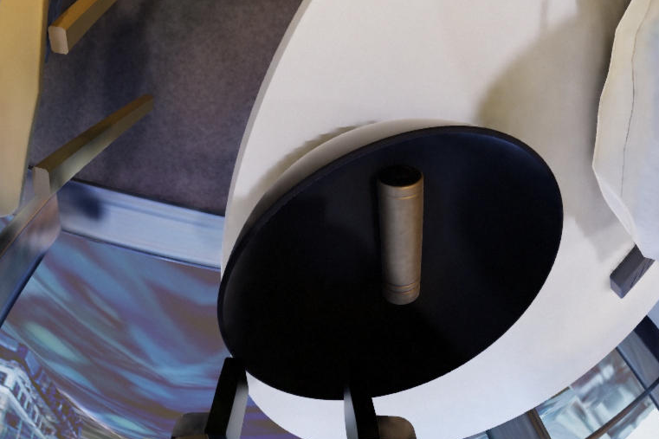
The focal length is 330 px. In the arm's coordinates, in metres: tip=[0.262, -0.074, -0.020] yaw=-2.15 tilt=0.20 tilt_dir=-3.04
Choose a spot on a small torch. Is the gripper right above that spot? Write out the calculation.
Small torch: at (405, 222)
Where the gripper would land: (281, 255)
Offset right in the image ≈ 0.062 m
Offset up in the image ≈ 0.029 m
Image right, in the arm's axes = (cos(yaw), sin(yaw)) = (cos(-2.15), sin(-2.15)) = (-0.547, -0.837)
Image up, in the arm's axes = (-sin(yaw), cos(yaw)) = (0.837, -0.547)
Move = offset right × image right + offset up × image up = 0.062 × (-0.547, -0.837) + 0.029 × (0.837, -0.547) = (-0.010, -0.068) m
Target = tip + move = (0.262, -0.074) + (-0.010, -0.068) = (0.252, -0.142) m
Distance to move = √((-0.010)² + (-0.068)²) = 0.069 m
Lined up (within 0.02 m)? 0.069 ≥ 0.02, so no
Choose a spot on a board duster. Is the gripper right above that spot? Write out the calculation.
Board duster: at (635, 265)
Where the gripper would land: (281, 255)
Offset right in the image ≈ 0.431 m
Offset up in the image ≈ -0.093 m
Image right, in the arm's axes = (cos(yaw), sin(yaw)) = (cos(-2.15), sin(-2.15)) = (-0.547, -0.837)
Image up, in the arm's axes = (-sin(yaw), cos(yaw)) = (0.837, -0.547)
Move = offset right × image right + offset up × image up = 0.431 × (-0.547, -0.837) + (-0.093) × (0.837, -0.547) = (-0.314, -0.310) m
Target = tip + move = (0.262, -0.074) + (-0.314, -0.310) = (-0.052, -0.384) m
Distance to move = √((-0.314)² + (-0.310)²) = 0.441 m
Lined up (within 0.02 m)? 0.441 ≥ 0.02, so no
